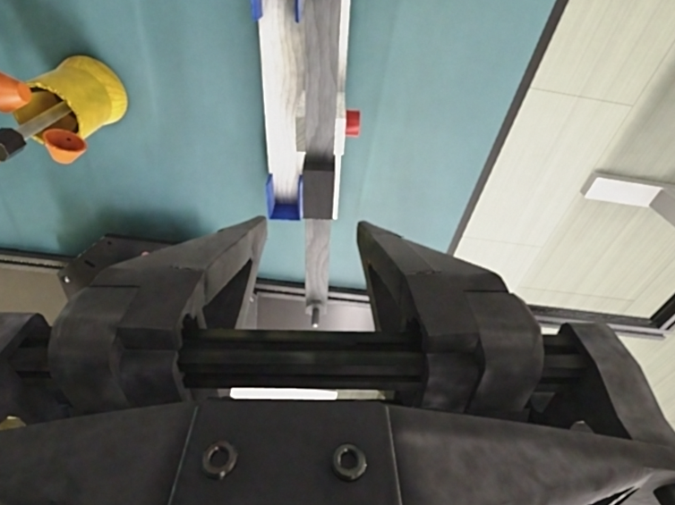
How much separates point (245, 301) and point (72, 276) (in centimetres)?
34.6

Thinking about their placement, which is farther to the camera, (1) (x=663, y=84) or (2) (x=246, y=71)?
(1) (x=663, y=84)

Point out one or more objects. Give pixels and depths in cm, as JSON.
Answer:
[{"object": "rotor", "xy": [4, 147], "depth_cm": 21.2}]

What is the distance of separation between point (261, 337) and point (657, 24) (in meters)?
1.28

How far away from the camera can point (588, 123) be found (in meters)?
1.06

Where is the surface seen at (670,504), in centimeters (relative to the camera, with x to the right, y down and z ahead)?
(6.0, 4.5, 6.7)

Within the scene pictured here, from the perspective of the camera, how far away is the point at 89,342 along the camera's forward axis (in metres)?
0.08

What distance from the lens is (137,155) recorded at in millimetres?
339

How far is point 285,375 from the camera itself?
0.09 metres

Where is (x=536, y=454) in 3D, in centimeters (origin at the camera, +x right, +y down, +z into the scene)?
(3.2, 3.3, 6.1)

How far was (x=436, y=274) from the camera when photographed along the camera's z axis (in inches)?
3.79

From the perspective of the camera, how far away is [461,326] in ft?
0.27

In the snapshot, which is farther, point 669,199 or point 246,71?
point 669,199

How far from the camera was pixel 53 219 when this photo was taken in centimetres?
38.2

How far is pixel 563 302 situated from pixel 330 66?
1663mm

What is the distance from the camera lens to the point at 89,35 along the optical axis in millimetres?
279

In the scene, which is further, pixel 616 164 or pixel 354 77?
pixel 616 164

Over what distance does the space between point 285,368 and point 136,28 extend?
0.997 ft
